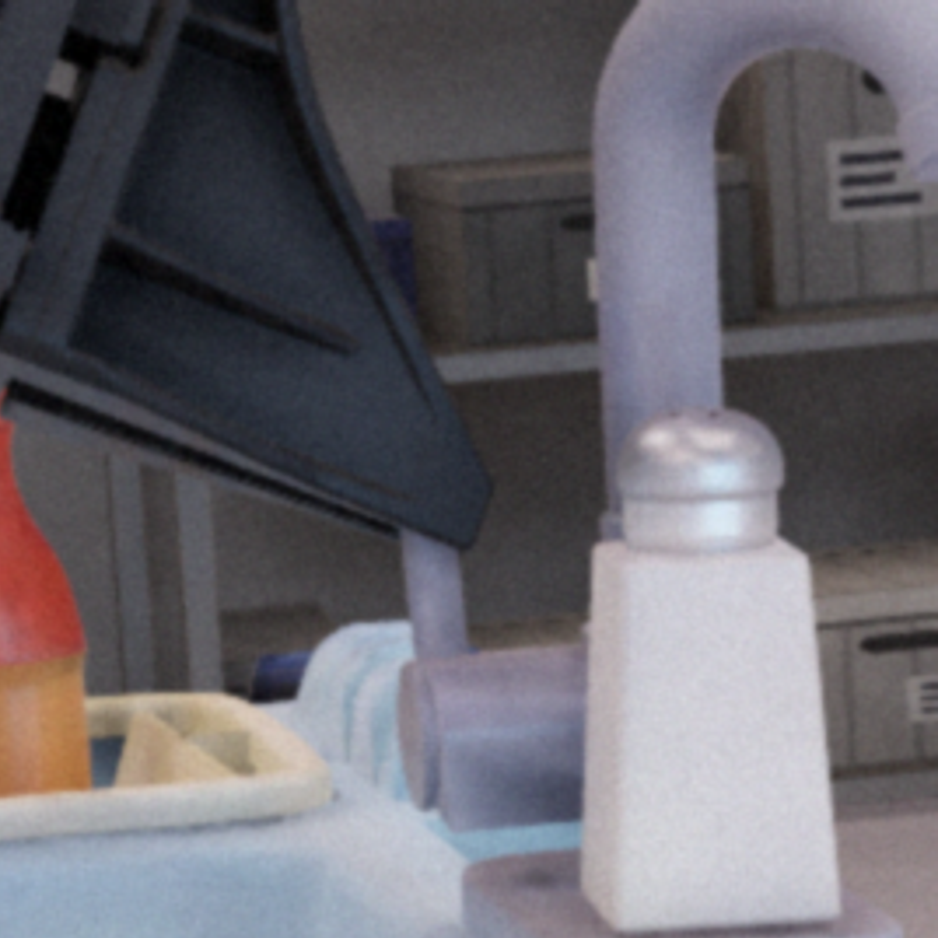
> What's your best estimate of how long the white shaker at (x=726, y=638) is (centimetres)?
Roughly 8.0 cm
> When you look at this photo, can you tell me which of the two, the yellow dish rack at (x=250, y=754) or the white shaker at (x=726, y=638), is positioned farther away from the camera that took it?
The yellow dish rack
> What's the as-the-crow-flies distance from the yellow dish rack at (x=250, y=754) to the grey faucet handle at (x=449, y=621) (centimetres)?
Roughly 21.1 cm
